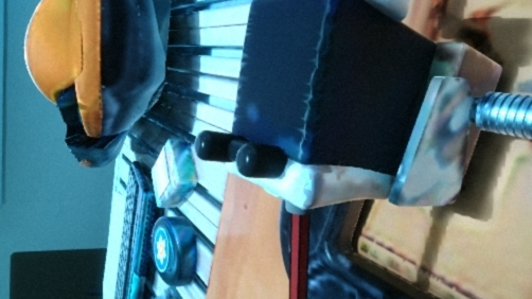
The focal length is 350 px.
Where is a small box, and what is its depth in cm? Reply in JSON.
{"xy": [169, 186], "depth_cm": 36.5}
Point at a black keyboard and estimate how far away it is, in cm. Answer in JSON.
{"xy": [136, 267], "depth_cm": 44.9}
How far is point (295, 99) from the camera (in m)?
0.10
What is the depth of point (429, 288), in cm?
15.7
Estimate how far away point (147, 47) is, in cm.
33.9
